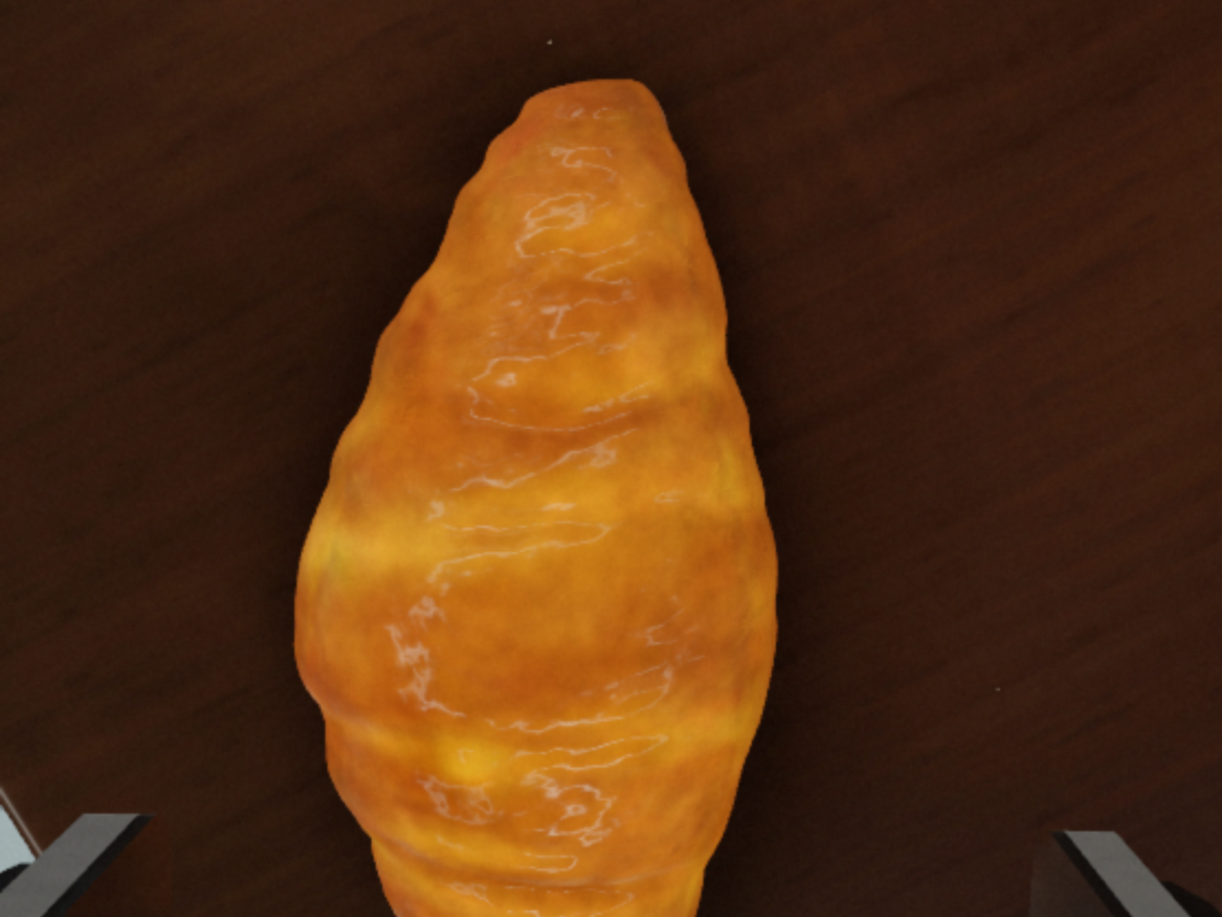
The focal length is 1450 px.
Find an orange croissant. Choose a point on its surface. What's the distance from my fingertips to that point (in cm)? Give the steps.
Where the fingertips would meet: at (607, 890), depth ≈ 15.0 cm
Orange croissant: at (603, 557), depth ≈ 19.3 cm
Forward = object depth − fingertip depth = 19.3 − 15.0 = 4.3 cm
Right of the fingertips ≈ -0.3 cm
Down from the fingertips ≈ -3.4 cm
Straight-line distance = √(forward² + right² + down²) = √(4.3² + (-0.3)² + (-3.4)²) = 5.5 cm
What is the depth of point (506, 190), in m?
0.20
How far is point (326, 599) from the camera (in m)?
0.20
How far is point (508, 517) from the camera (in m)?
0.19
